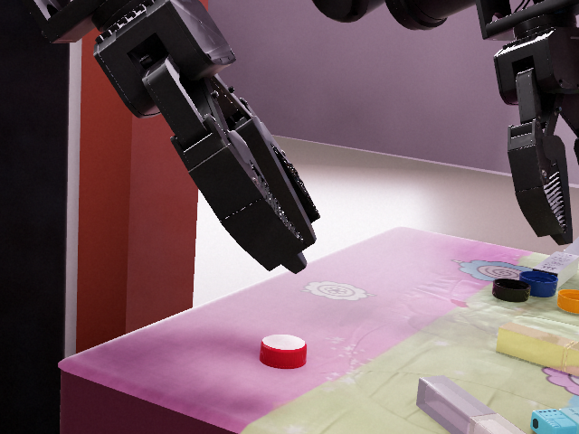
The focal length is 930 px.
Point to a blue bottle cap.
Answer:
(539, 287)

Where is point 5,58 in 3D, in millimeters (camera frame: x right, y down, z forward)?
(-251, -140, 816)

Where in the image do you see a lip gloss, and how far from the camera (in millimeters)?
(446, 407), 524 millimeters

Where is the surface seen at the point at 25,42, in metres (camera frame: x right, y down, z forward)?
(-0.238, -0.157, 0.833)

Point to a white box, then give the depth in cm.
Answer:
(561, 269), 81.0 cm

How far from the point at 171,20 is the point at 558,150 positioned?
0.362 metres

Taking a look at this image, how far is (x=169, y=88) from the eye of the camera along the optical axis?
0.481 metres

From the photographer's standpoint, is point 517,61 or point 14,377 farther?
point 14,377

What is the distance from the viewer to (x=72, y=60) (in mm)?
1236

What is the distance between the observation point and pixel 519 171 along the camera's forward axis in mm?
721

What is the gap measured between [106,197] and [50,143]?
0.351 meters

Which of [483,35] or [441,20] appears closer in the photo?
[483,35]

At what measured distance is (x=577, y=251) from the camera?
55.80 inches

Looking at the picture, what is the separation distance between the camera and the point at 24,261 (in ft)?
2.891

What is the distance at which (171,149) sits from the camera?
126.4cm

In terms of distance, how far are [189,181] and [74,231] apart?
175 millimetres

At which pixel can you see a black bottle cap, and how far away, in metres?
(502, 293), 0.764 metres

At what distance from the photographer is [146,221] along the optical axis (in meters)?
1.245

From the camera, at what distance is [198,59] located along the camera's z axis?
0.493 meters

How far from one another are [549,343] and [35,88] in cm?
50.9

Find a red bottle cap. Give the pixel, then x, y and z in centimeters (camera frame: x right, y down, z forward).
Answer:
(286, 356), at (-0.2, 8.9, 59.2)

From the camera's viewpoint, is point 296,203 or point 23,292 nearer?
point 296,203
